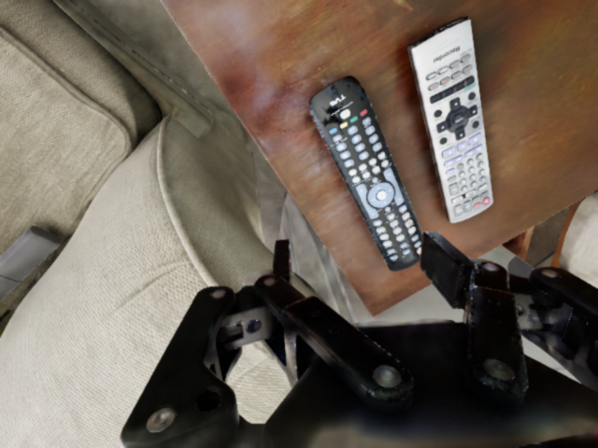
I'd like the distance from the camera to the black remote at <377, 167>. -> 28.7 cm
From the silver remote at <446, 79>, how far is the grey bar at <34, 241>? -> 51.3 cm
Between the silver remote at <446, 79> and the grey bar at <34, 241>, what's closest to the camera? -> the silver remote
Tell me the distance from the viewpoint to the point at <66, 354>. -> 26.6 cm
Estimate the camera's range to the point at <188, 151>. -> 42.5 cm
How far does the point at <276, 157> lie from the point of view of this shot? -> 29.9 cm
